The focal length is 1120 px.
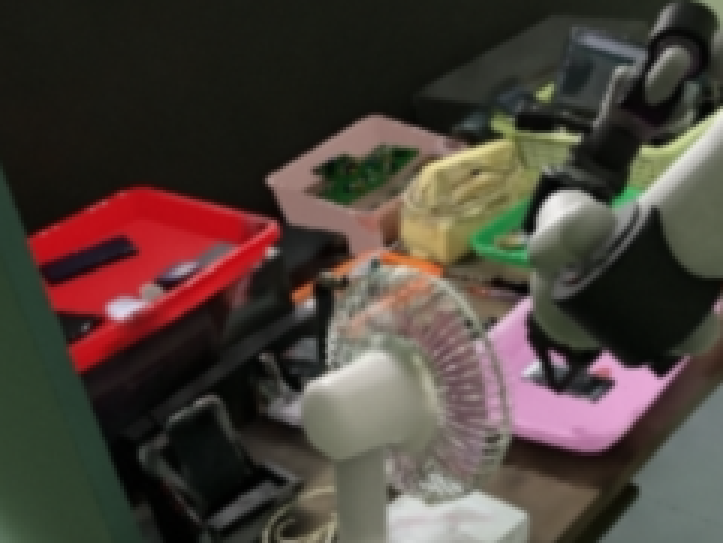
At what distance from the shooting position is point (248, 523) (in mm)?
1048

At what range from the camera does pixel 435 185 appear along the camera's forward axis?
4.805 ft

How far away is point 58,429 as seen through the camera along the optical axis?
2.425 feet

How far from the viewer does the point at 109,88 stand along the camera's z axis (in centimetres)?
144.8

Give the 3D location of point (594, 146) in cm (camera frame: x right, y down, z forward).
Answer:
(25.3, -13.5, 121.5)

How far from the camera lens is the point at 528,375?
3.707ft

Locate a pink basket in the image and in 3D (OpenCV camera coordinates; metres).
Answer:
(311,206), at (-0.067, -0.088, 1.586)

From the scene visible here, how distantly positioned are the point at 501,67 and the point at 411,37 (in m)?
0.168

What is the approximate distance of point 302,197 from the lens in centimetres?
158.1

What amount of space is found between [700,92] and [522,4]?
0.554 metres

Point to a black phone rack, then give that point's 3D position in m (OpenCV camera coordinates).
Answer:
(164,532), at (-0.188, 0.250, 1.075)

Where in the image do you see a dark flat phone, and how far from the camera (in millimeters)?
(82, 257), 1290 millimeters

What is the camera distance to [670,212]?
60.9 centimetres

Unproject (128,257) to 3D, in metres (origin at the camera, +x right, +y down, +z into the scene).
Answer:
(-0.259, -0.013, 1.288)

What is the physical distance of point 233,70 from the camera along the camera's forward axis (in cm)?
158.9
